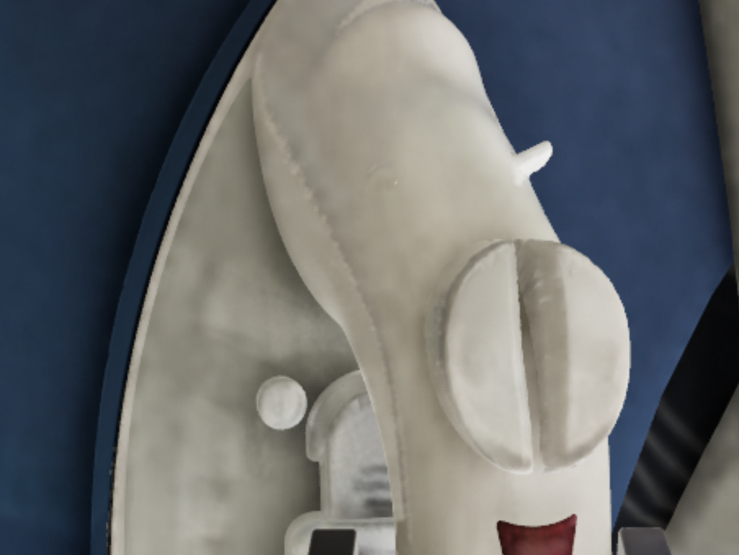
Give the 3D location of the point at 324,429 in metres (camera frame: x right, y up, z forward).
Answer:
(-0.008, -0.029, 0.220)

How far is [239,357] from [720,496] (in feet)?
0.579

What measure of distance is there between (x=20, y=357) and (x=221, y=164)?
7.1 cm

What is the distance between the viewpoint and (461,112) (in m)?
0.191

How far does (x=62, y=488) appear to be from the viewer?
27.1 cm

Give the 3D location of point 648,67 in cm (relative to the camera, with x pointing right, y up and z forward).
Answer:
(7.5, 5.7, 30.5)

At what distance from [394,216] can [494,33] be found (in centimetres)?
13.3

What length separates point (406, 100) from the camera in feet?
0.637

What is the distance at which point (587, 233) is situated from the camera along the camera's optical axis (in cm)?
30.2

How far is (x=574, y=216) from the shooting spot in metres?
0.301

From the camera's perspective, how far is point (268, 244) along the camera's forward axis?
233mm

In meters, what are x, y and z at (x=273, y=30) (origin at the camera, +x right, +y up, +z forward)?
(-0.020, 0.052, 0.241)

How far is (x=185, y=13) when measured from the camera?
27.6 cm

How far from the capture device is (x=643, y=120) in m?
0.305

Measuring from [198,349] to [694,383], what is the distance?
0.196 meters

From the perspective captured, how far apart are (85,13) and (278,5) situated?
5.3 centimetres

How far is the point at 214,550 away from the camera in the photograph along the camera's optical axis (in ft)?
0.758
